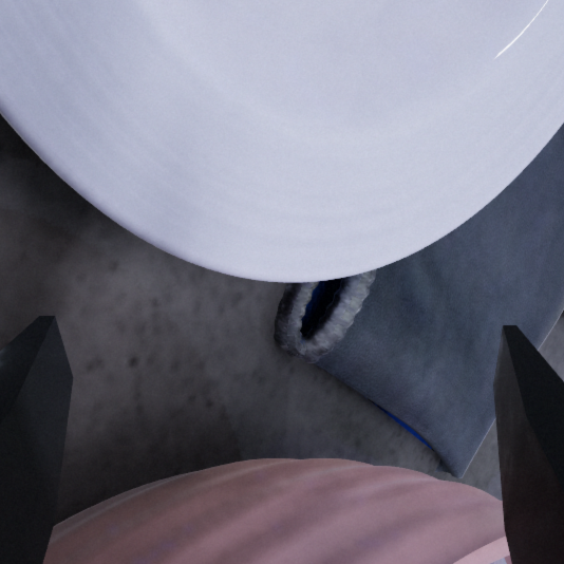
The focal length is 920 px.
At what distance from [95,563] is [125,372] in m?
0.060

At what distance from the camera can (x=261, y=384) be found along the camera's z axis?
0.817ft

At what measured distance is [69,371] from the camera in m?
0.103

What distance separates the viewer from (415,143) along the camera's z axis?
20.4 centimetres

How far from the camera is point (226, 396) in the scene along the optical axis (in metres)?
0.240

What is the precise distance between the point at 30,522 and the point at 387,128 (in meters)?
0.129

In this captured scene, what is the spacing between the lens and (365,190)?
194mm

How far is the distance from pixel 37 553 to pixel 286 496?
0.080m

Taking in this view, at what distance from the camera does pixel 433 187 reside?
0.210m

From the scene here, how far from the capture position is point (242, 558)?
0.149m

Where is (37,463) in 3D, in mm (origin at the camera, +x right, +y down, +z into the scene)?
(-24, 18, 92)

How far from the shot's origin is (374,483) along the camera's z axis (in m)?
0.180

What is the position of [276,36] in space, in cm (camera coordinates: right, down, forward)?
(-0.1, -5.0, 18.9)

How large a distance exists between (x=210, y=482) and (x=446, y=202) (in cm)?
8.4

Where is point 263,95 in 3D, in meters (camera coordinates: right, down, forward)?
(-0.003, -0.035, 0.173)

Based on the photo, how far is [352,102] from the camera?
0.639ft
